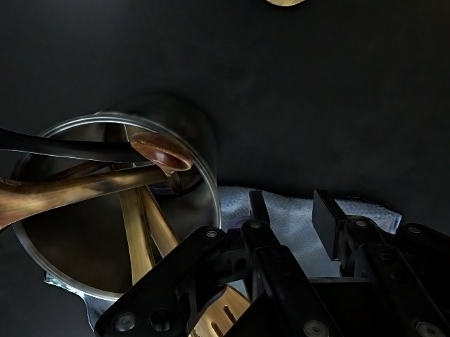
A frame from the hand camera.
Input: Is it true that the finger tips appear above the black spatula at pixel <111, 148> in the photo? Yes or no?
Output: no
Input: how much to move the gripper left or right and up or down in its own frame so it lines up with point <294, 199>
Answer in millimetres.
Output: 46 mm to the right, then 76 mm down
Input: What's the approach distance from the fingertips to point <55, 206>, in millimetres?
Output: 31 mm
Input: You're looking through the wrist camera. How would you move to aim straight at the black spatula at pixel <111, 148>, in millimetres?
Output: 115 mm to the left, then 20 mm up
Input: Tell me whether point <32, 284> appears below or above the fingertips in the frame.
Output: below
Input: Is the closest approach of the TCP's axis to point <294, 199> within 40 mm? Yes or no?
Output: no
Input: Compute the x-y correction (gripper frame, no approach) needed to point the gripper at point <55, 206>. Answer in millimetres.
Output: 151 mm to the left, then 16 mm down
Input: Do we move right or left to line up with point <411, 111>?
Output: right
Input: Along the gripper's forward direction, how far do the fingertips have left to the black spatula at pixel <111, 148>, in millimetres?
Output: 50 mm
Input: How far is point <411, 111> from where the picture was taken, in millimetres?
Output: 337 mm
